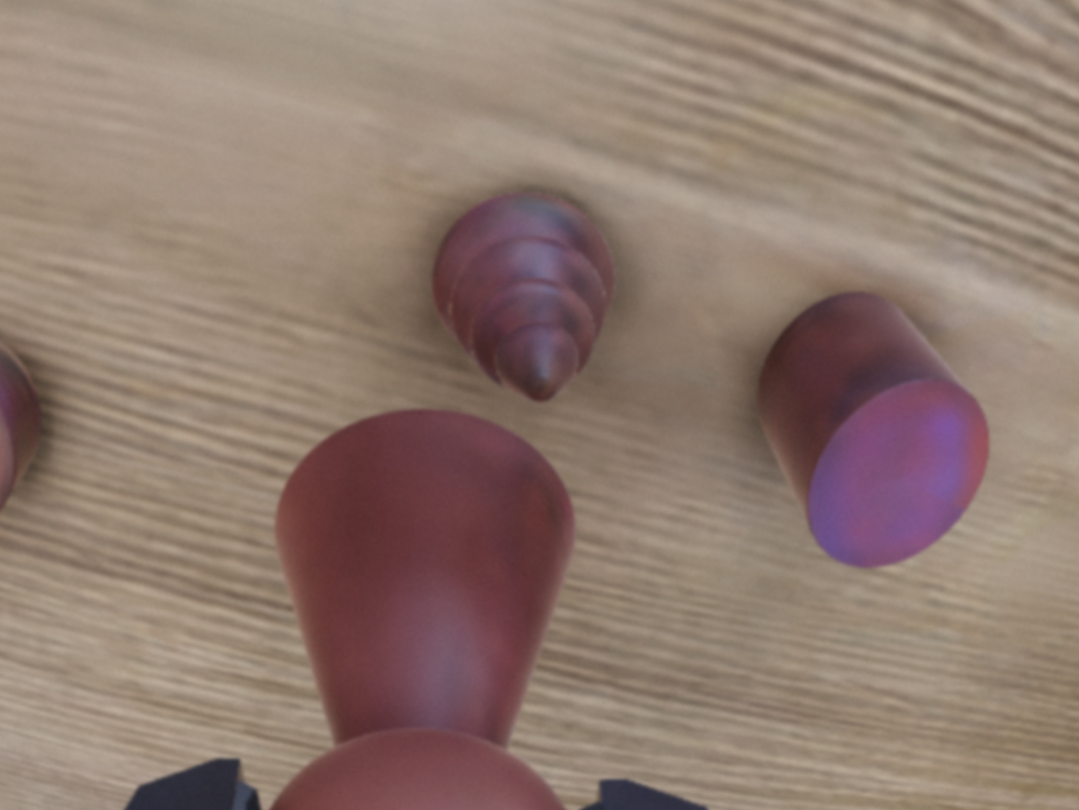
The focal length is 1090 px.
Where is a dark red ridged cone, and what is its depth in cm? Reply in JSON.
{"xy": [501, 288], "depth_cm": 17.9}
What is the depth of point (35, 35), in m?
0.187
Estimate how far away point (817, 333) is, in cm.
20.5
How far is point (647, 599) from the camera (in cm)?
25.1
